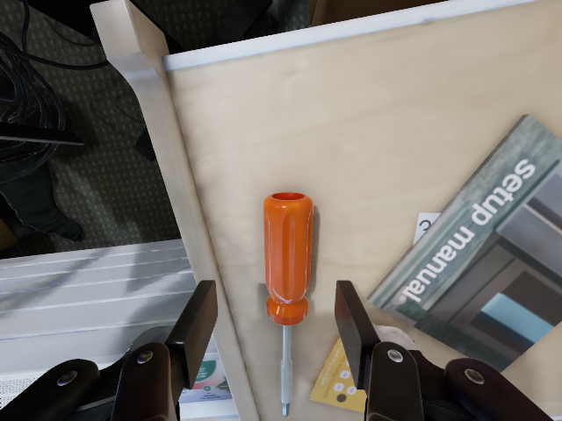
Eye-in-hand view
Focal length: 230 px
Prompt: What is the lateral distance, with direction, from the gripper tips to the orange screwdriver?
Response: right 0.3 inches

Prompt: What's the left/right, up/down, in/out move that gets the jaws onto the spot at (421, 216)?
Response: right 3.9 inches, then up 1.0 inches, then forward 1.8 inches

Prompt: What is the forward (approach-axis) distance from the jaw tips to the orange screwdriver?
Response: 0.8 inches

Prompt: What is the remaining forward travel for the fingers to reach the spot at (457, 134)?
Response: 1.9 inches

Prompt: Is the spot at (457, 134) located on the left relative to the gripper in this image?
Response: no

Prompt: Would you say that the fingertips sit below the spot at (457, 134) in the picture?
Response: yes

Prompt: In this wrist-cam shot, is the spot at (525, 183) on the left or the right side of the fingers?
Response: right

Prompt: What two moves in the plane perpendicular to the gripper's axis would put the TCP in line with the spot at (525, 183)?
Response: right 6.3 inches, then up 1.9 inches

